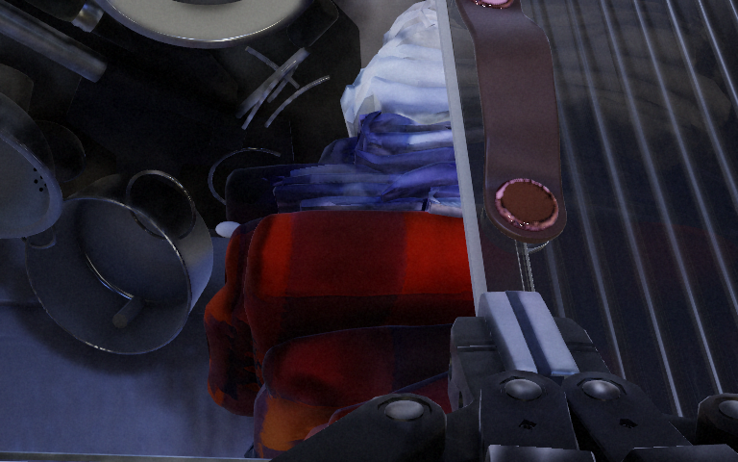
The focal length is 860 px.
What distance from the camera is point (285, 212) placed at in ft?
1.089

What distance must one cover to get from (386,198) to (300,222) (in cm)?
3.5

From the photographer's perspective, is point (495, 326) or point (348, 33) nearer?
point (495, 326)

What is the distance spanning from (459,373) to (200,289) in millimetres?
289

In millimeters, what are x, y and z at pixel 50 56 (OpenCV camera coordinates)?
(-131, -72, 352)

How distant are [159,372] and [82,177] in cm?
11.4

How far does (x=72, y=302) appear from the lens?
1.422ft

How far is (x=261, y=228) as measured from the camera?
0.310 metres

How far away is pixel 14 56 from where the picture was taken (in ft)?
1.281

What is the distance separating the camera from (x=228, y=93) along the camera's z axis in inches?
15.75

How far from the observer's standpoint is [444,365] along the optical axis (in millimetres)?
307

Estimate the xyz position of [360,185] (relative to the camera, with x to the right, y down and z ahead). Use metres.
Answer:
(-0.003, -0.017, 0.320)

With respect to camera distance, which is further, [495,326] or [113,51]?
[113,51]

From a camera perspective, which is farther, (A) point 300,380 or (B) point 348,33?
(B) point 348,33

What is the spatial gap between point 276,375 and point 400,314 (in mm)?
52

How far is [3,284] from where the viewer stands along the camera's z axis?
468 mm

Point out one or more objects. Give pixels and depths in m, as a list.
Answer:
- round grey pan (143, 264): 0.445 m

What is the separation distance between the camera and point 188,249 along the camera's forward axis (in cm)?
40.0
